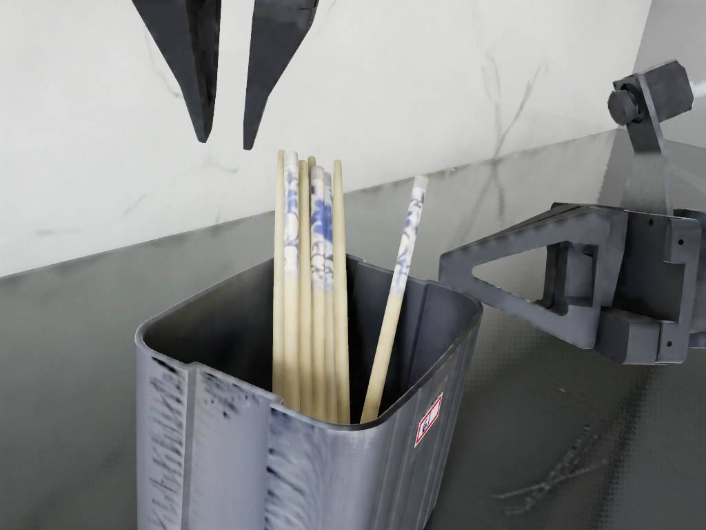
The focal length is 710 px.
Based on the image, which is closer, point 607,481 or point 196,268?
point 607,481

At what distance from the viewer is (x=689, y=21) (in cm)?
166.5

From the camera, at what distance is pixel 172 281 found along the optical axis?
0.607 metres

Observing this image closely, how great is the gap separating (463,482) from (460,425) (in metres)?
0.058

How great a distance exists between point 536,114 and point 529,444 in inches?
40.08

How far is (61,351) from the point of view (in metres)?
0.481

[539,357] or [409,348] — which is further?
[539,357]

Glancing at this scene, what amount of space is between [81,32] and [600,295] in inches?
17.62

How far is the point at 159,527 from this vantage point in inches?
11.59

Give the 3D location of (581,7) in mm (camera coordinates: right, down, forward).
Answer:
(441, -497, 1365)

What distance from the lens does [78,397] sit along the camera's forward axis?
43.5 cm

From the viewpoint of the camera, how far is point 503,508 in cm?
39.3

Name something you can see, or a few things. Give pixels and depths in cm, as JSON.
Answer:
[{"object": "wooden chopstick", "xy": [320, 355], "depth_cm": 34.4}]

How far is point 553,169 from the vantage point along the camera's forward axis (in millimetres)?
1246

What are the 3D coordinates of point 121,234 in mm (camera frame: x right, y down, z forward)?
(-215, -28, 657)

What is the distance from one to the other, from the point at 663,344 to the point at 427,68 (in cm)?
74.7

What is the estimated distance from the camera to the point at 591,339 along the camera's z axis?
33.7 centimetres

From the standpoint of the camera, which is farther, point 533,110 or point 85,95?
point 533,110
